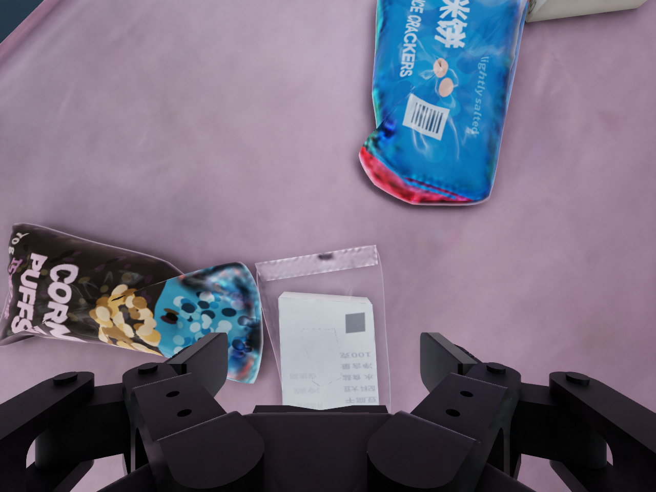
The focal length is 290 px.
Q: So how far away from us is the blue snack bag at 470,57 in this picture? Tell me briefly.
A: Somewhere near 19.9 centimeters.
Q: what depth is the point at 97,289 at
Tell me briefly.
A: 19.8 centimeters or so.
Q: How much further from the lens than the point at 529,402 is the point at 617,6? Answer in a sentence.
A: The point at 617,6 is farther by 15.2 centimeters.
